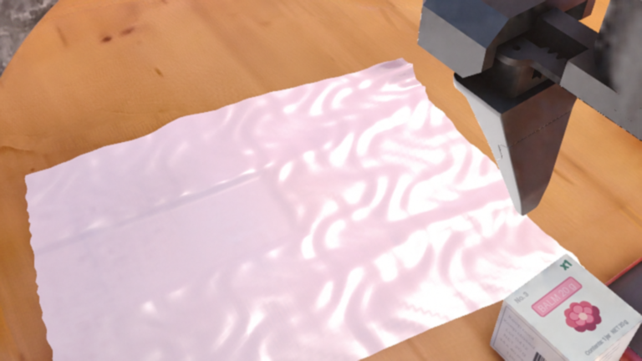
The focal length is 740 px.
Of the surface at (32, 170) and the surface at (518, 23), nearest the camera position is the surface at (518, 23).
Comparing the surface at (364, 52) and the surface at (496, 58), the smaller distance from the camera belongs to the surface at (496, 58).
As the crow flies, the surface at (518, 23) to the surface at (599, 36) is 4 centimeters.
Of the pair the surface at (571, 273) and the surface at (21, 50), the one farther out is the surface at (21, 50).
From the look of it, the surface at (599, 36) is 23 centimeters from the camera.
The surface at (571, 273) lies at a distance from the surface at (364, 52) of about 24 centimeters.
